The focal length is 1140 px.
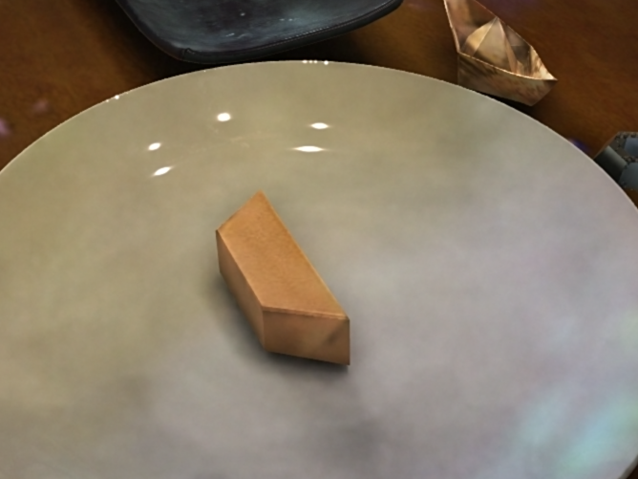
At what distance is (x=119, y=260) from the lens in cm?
37.1

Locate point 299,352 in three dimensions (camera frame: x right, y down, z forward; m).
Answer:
(-0.006, 0.034, 0.342)

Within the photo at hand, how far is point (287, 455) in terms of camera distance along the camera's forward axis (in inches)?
12.53

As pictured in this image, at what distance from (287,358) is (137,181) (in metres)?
0.09

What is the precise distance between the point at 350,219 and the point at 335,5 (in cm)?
11.6

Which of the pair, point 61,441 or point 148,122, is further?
point 148,122

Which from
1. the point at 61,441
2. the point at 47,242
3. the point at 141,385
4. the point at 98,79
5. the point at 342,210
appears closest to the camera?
the point at 61,441

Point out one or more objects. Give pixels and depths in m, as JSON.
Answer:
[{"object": "wooden block", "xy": [274, 287], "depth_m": 0.338}]

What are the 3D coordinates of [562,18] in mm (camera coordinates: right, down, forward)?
(107, -97, 498)

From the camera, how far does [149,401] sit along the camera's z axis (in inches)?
13.02

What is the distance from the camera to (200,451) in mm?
318

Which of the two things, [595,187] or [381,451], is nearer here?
[381,451]

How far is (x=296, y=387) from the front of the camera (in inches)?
13.25

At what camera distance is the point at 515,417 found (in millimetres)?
326

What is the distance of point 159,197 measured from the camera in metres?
0.39

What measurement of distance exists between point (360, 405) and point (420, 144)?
11.5 cm

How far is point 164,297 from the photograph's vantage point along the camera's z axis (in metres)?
0.36

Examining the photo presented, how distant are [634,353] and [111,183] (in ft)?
0.59
